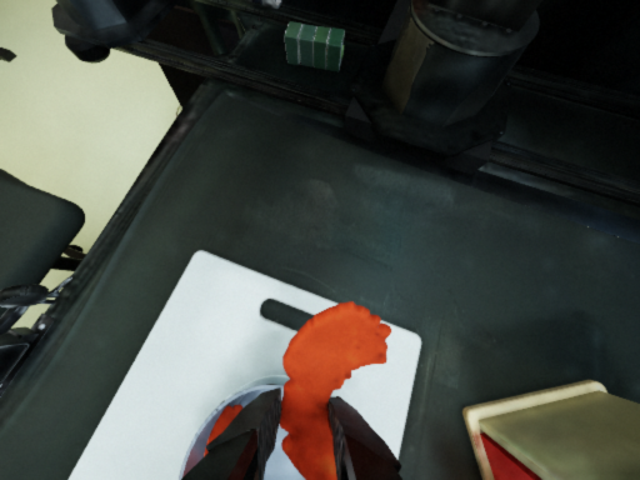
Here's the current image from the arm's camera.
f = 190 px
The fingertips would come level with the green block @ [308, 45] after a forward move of 20.3 centimeters.
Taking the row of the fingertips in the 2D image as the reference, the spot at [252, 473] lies below it.
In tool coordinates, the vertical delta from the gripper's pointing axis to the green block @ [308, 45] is 37.9 centimeters up.
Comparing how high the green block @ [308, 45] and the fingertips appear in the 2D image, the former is higher.
